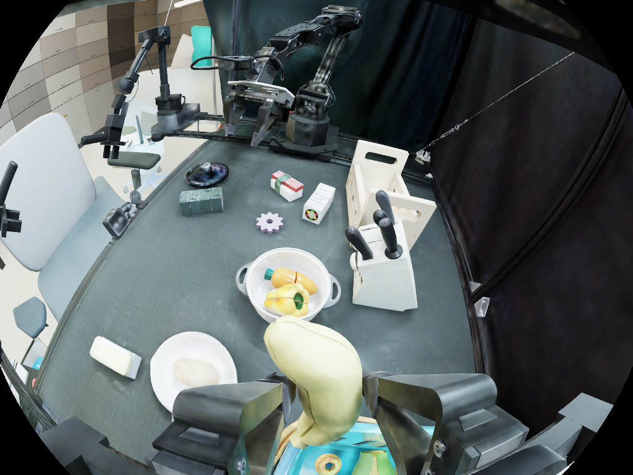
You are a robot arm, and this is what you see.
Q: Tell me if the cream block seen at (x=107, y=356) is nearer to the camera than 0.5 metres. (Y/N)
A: Y.
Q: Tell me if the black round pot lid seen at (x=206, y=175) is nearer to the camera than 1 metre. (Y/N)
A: Y.
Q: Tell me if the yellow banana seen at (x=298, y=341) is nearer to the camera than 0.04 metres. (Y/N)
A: N.
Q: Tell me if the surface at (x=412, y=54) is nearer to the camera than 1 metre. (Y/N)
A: Y.
